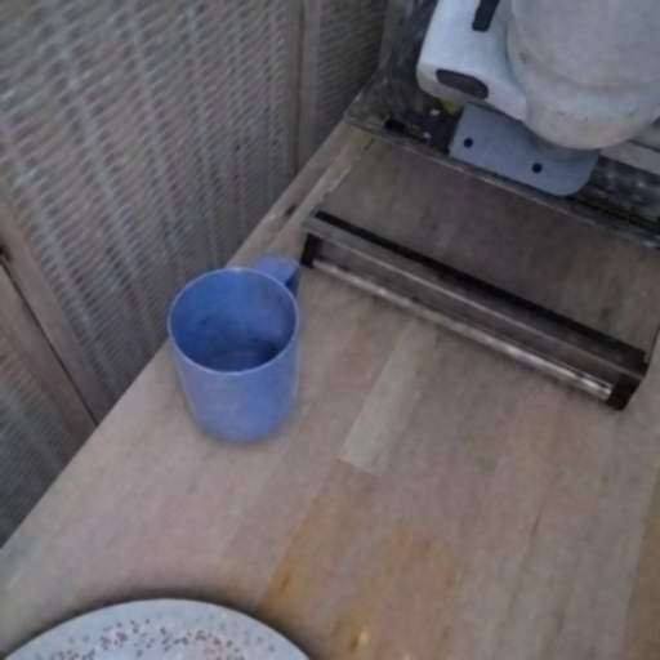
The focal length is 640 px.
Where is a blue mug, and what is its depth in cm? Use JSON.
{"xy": [228, 378], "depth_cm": 37.9}
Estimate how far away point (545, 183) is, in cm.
39.3
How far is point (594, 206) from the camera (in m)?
0.572
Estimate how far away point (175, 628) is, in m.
0.376
